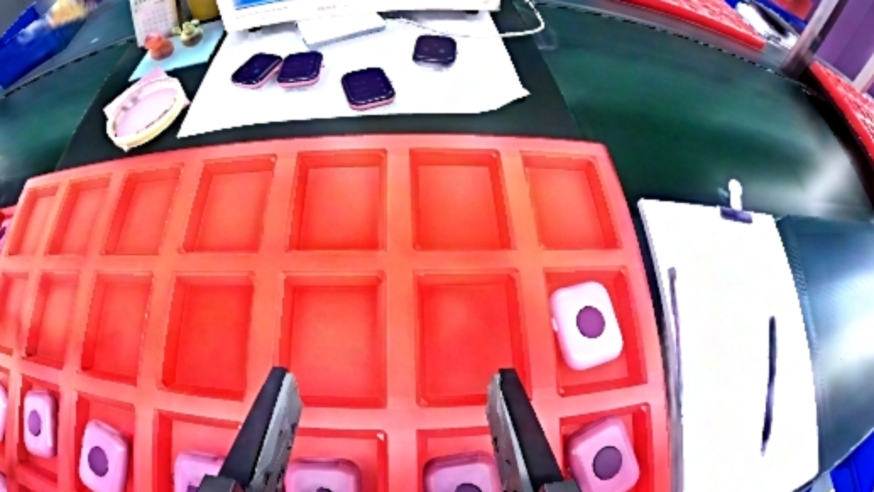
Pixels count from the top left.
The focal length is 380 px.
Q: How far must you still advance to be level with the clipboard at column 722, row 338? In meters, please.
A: 0.111 m
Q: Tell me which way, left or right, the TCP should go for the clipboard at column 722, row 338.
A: right
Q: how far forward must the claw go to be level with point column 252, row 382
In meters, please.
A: 0.054 m
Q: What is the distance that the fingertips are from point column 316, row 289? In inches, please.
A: 4.5 in
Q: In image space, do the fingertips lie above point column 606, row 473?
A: yes
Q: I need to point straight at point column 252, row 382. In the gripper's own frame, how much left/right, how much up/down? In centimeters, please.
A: left by 7.1 cm, down by 5.2 cm
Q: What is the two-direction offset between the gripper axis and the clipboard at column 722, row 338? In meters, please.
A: right by 0.273 m, down by 0.087 m
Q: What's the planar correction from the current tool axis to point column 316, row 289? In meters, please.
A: left by 0.044 m, down by 0.025 m
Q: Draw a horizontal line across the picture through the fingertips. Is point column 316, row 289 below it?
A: no
